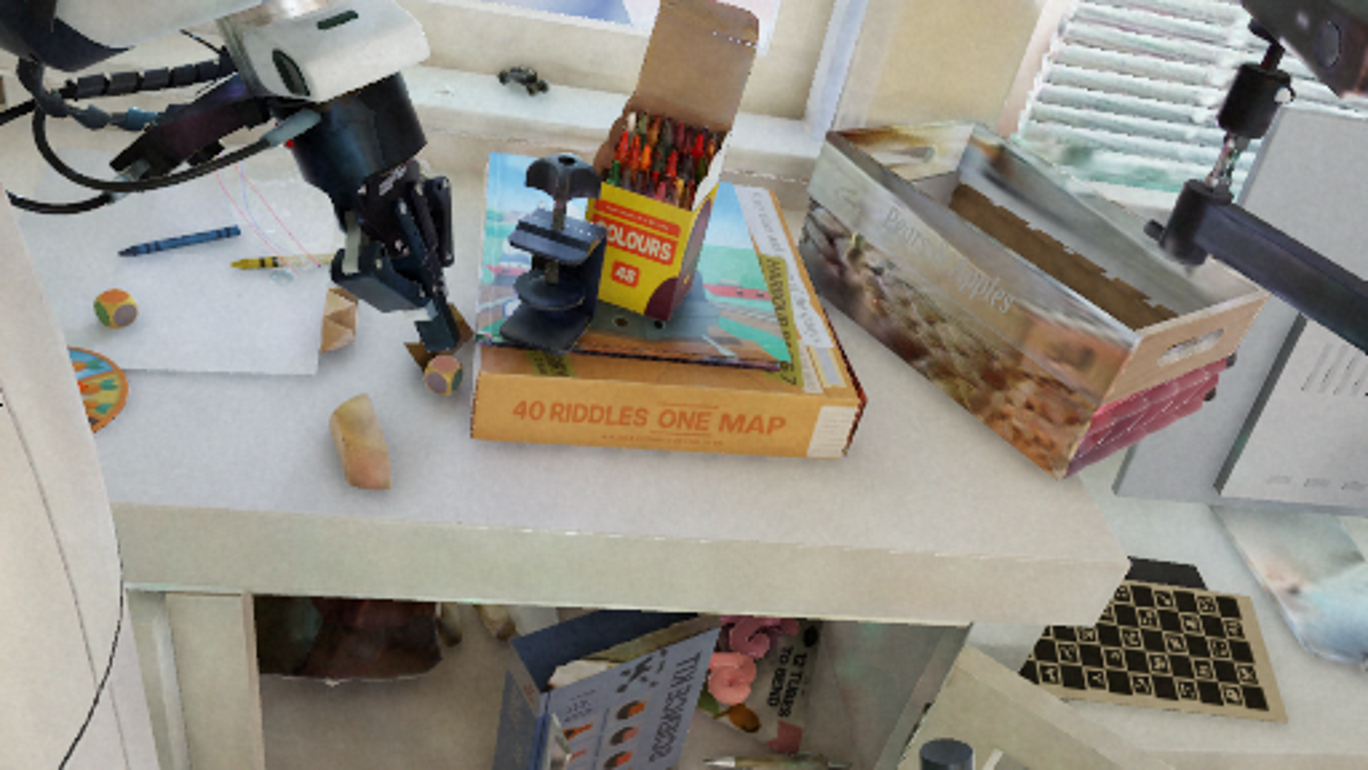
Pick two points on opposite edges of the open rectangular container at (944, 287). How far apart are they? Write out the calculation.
Physical size ~ 35.5 cm
Edges: (812, 178), (1201, 408)
Apparent size = sqrt((1201 - 812)**2 + (408 - 178)**2) = 452 px
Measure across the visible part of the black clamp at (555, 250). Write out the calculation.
Physical size ~ 12.1 cm
Edges: (539, 350), (571, 155)
Apparent size = sqrt((571 - 539)**2 + (350 - 155)**2) = 198 px
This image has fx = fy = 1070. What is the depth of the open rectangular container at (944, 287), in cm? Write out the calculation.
Depth = focal length * physical size / apparent size = 1070 * 35.5 / 452 = 84.0 cm
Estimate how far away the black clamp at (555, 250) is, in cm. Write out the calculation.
Depth = focal length * physical size / apparent size = 1070 * 12.1 / 198 = 65.4 cm
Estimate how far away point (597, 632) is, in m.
0.829
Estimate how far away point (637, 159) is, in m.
0.687
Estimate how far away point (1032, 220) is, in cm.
93.2
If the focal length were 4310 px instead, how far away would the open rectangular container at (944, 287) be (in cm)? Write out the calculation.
Depth = focal length * physical size / apparent size = 4310 * 35.5 / 452 = 338.5 cm
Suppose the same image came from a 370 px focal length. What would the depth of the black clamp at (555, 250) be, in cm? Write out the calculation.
Depth = focal length * physical size / apparent size = 370 * 12.1 / 198 = 22.6 cm
